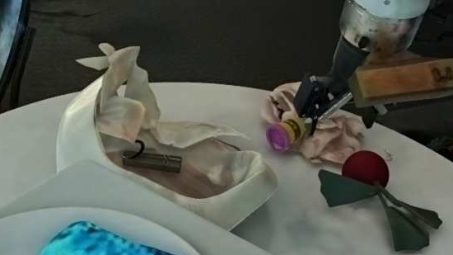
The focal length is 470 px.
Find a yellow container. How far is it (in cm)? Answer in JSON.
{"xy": [296, 125], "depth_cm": 82.1}
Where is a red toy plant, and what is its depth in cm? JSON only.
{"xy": [362, 168], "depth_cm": 72.3}
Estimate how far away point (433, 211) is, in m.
0.749
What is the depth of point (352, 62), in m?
0.564
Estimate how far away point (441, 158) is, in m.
0.900
